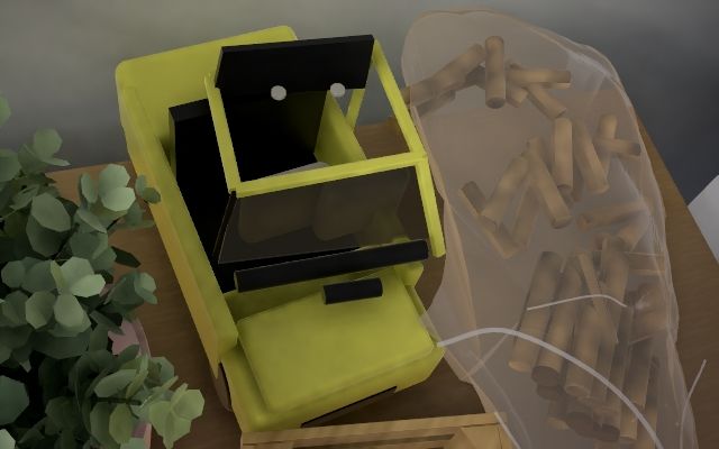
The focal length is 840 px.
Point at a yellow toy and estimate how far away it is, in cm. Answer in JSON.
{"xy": [257, 136], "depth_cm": 38.2}
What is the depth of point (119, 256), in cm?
29.1
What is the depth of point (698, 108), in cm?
69.7
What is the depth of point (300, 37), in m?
0.471
